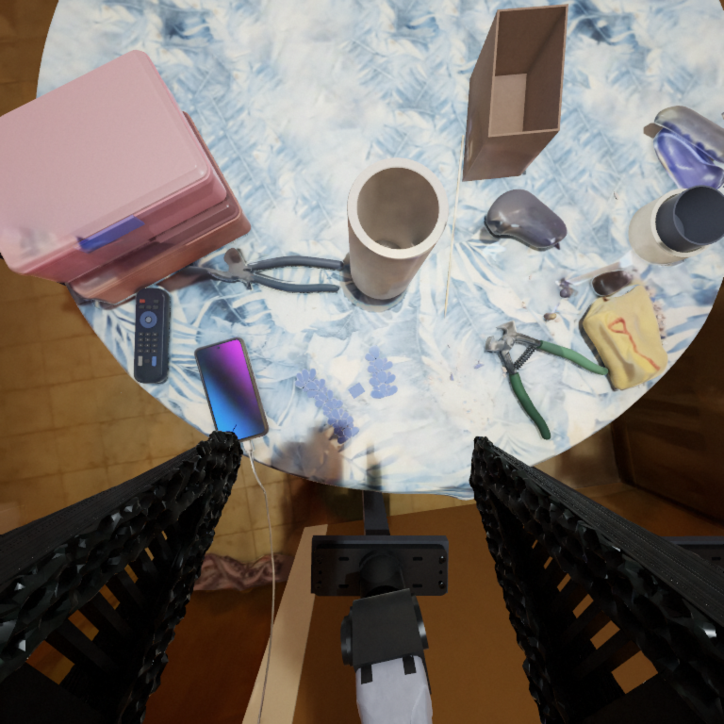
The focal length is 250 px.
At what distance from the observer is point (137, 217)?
30.1 centimetres

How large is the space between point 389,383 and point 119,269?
415mm

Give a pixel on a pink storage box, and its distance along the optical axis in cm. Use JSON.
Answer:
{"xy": [58, 195], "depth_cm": 28.9}

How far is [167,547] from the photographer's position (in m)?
0.067

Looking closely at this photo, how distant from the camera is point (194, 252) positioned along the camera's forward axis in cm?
37.9

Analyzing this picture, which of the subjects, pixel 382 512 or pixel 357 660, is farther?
pixel 382 512

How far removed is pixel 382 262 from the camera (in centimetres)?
26.3

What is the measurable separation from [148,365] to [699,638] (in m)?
0.505

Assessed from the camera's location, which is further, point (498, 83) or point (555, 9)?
point (498, 83)

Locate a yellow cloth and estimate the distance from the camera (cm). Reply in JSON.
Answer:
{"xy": [626, 346], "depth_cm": 37.2}

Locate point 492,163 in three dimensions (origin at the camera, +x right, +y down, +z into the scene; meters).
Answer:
(0.196, -0.298, 0.378)

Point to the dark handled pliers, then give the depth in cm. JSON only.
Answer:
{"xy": [232, 259], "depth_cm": 38.9}

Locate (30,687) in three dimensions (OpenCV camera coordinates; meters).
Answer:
(-0.051, 0.050, 0.038)

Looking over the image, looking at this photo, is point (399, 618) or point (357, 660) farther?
point (399, 618)

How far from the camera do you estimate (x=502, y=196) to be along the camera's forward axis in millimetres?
386

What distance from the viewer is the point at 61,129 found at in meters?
0.289

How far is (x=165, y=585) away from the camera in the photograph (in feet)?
0.211

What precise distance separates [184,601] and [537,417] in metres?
0.461

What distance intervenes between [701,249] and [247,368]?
72.3cm

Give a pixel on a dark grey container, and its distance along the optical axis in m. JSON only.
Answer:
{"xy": [696, 215], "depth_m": 0.398}

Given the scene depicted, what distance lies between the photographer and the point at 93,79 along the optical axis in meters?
0.290
